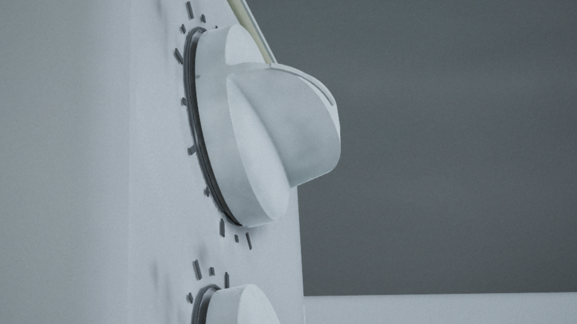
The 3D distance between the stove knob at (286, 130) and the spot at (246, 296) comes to 6 centimeters.
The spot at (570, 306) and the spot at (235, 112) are 25 centimeters apart.
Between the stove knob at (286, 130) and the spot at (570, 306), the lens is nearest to the stove knob at (286, 130).
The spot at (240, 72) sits 39 centimeters from the camera.
